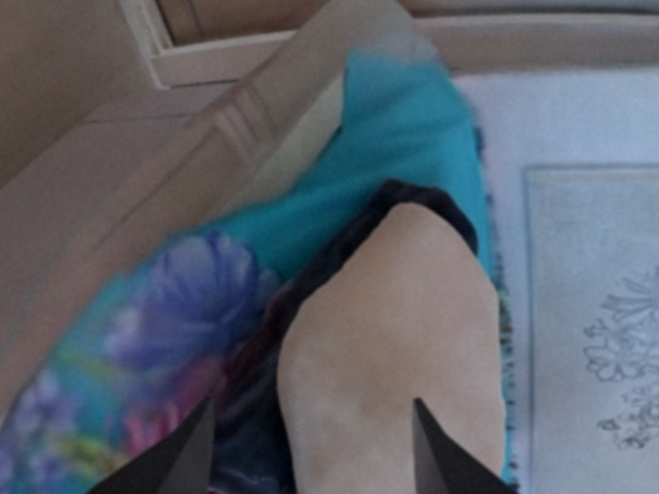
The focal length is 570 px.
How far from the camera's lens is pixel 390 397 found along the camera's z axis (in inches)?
9.52

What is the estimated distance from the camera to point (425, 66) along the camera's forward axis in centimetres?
46.4

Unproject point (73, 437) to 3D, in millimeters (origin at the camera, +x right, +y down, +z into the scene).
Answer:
(-113, 84, 226)

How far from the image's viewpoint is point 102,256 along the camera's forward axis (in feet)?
0.85

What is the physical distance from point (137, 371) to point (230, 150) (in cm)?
13.3

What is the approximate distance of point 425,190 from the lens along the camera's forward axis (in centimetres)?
38.2

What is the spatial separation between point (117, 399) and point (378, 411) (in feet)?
0.39

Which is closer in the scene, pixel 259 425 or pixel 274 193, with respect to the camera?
pixel 259 425

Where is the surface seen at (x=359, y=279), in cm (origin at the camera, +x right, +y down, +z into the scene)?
(1.4, 1.5, 27.1)

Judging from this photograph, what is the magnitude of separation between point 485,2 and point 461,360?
0.44m

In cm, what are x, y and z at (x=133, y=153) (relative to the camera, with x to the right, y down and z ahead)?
(-19.2, -9.1, 53.2)

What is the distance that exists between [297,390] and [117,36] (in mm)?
694

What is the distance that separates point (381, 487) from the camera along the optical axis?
252 mm

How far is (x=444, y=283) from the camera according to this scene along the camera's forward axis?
306 millimetres

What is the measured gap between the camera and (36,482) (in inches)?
8.32

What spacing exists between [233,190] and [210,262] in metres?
0.04

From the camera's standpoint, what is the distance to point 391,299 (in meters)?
0.27

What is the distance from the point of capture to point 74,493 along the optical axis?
21.6cm

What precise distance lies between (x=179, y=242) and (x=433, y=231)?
0.467ft
